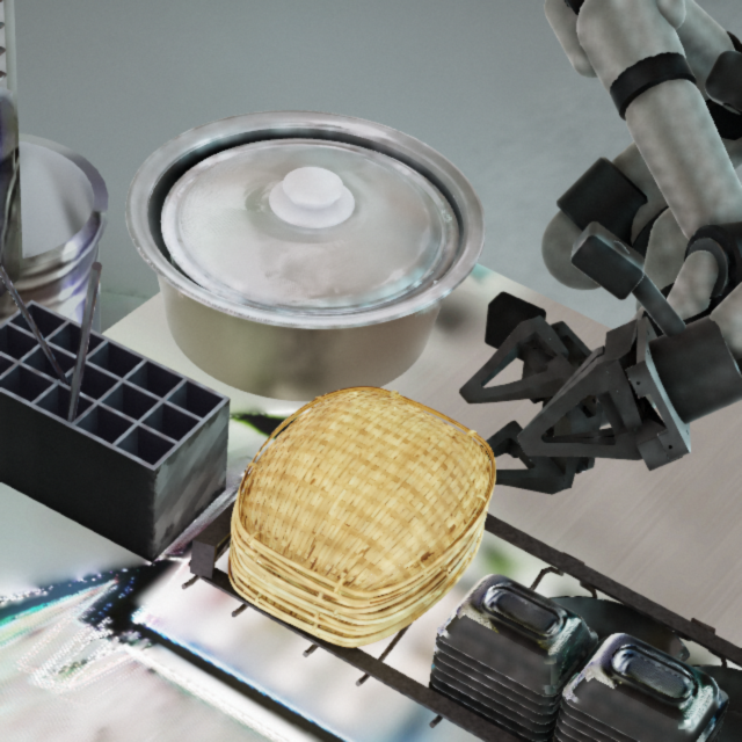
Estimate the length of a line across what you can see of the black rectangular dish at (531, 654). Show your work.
Real size ~ 6.1 cm
Opposite edges: (497, 672), (540, 593)
Size in the image = sqrt((540 - 497)**2 + (672 - 593)**2) = 90 px
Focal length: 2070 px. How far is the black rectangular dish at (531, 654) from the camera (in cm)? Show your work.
Distance from the camera = focal length * real size / size in the image = 2070 * 6.1 / 90 = 140.3 cm
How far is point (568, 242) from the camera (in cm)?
186.7
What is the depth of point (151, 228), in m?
1.63
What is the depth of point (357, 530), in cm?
135.8
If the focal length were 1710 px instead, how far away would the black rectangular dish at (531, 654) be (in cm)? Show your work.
Distance from the camera = focal length * real size / size in the image = 1710 * 6.1 / 90 = 115.9 cm
